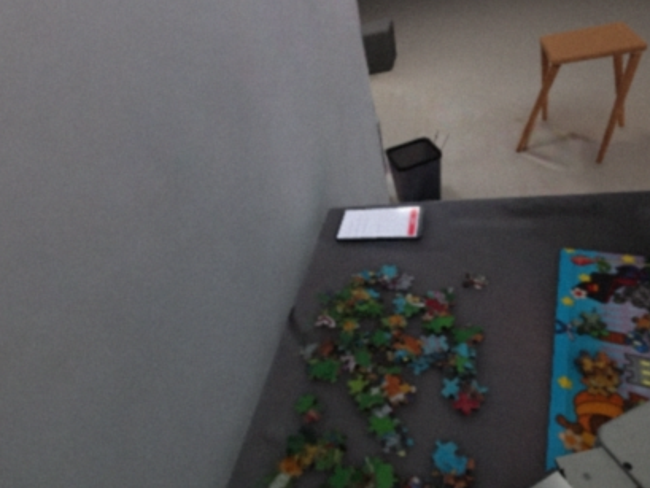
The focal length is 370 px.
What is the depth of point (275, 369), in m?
0.483
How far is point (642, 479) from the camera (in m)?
0.262
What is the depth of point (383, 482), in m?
0.352
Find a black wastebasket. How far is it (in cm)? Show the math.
Location: (409, 170)
Endpoints: (392, 178), (441, 165)
Span in the image = sqrt((441 - 392)^2 + (178 - 165)^2) = 51 px
Physical span ≈ 23.0 cm
Depth = focal length * physical span / span in the image = 370 * 23.0 / 51 = 166.9 cm
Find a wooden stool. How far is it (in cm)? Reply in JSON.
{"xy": [569, 48], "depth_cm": 158.1}
